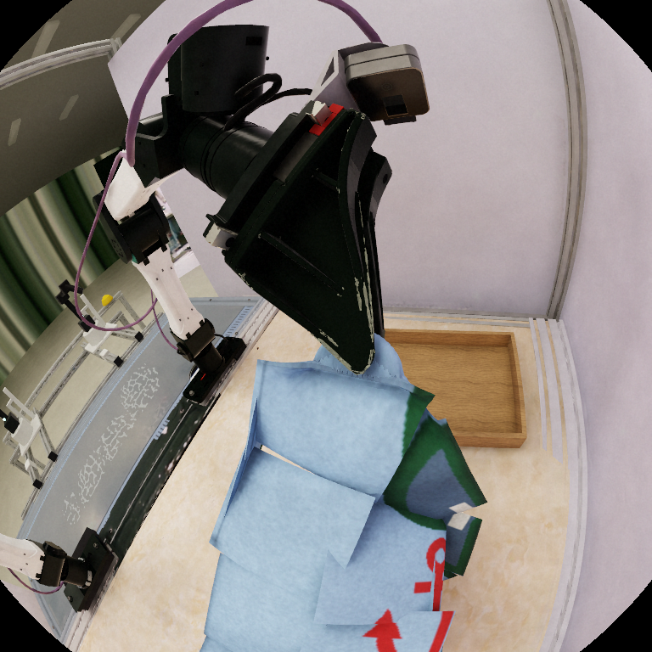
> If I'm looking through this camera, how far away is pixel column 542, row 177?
about 36.4 cm
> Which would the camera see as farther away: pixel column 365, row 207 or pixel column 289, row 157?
pixel column 365, row 207
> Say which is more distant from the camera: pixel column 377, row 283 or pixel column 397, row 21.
pixel column 397, row 21
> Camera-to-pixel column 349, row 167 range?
about 11.3 cm
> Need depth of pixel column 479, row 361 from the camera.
about 49.2 cm
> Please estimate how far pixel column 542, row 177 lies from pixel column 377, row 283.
about 49.4 cm
